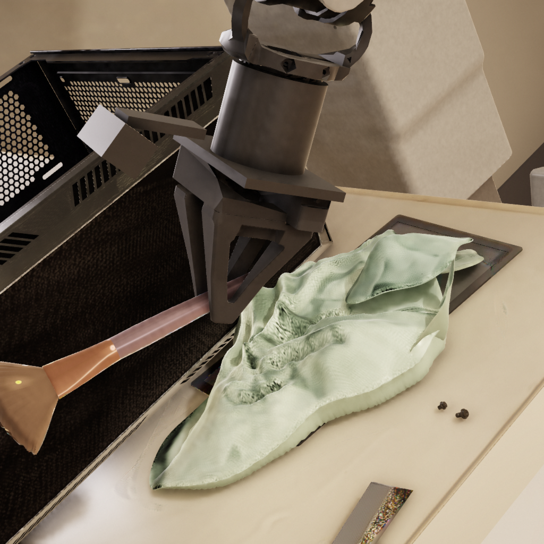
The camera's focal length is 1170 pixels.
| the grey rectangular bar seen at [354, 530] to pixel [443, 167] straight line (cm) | 59.7 |
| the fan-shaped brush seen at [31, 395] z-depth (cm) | 66.9 |
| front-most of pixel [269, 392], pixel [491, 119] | pixel [269, 392] |
